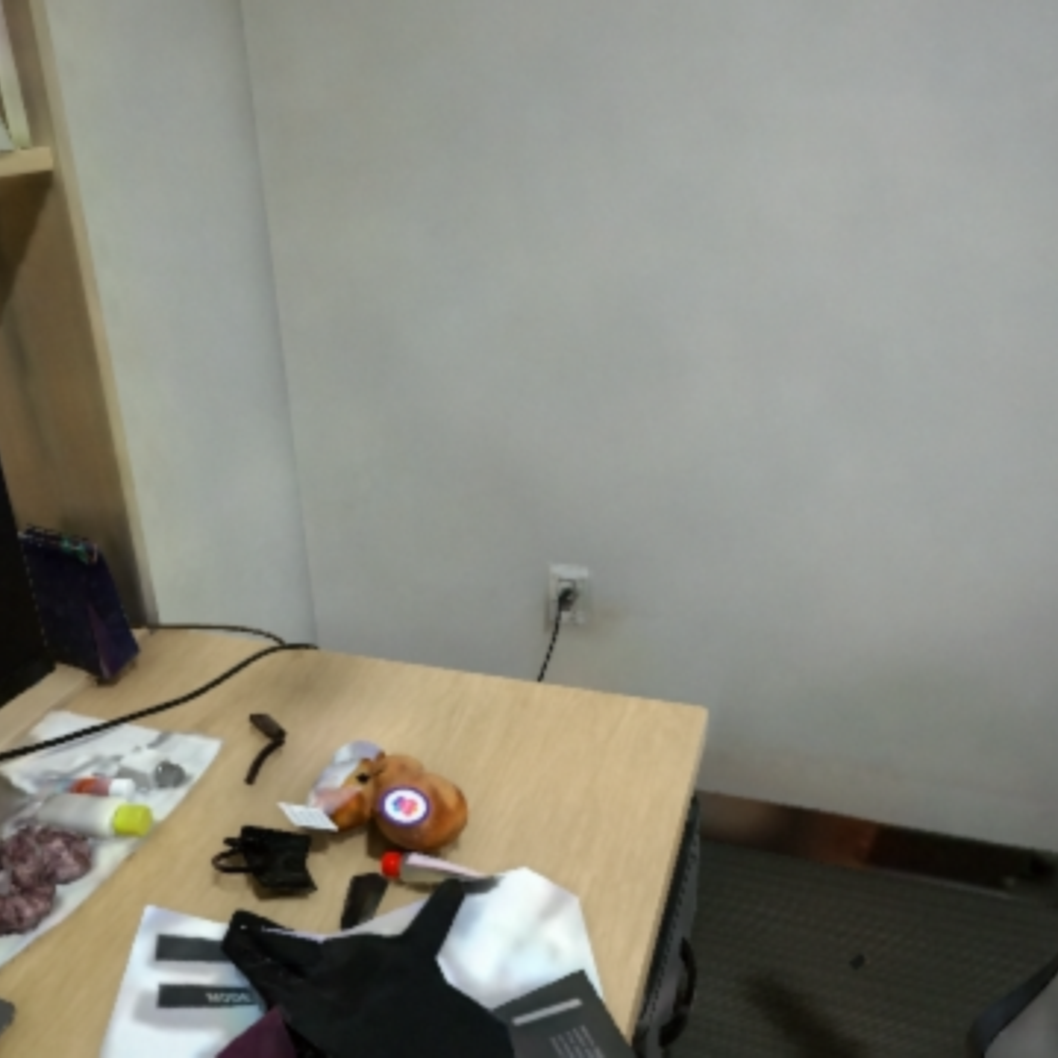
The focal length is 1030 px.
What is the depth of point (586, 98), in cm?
143.7
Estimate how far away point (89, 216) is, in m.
1.30
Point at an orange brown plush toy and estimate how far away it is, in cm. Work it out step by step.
Pixel: (430, 818)
Opposite edges: (317, 781), (467, 810)
Size in the image = sqrt((467 - 317)^2 + (810 - 781)^2) = 153 px
Physical size: about 11.7 cm
Depth = focal length * physical size / size in the image = 1030 * 11.7 / 153 = 78.8 cm
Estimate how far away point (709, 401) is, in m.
1.54
